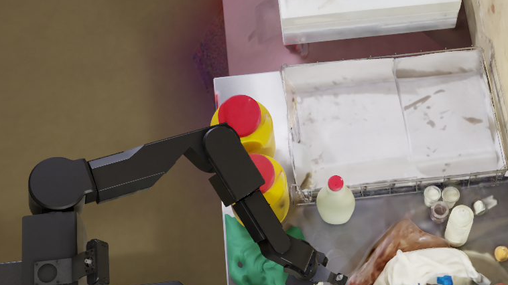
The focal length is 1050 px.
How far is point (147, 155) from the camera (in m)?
2.273
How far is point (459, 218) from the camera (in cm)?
255.1
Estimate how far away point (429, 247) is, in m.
2.682
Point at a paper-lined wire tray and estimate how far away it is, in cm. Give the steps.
Location: (389, 108)
Opposite edges: (288, 134), (497, 114)
Apparent size = √((497 - 288)² + (134 - 114)²) = 210 px
Physical size ≈ 56.6 cm
Depth = focal length × physical size / apparent size = 1050 × 56.6 / 210 = 283.0 cm
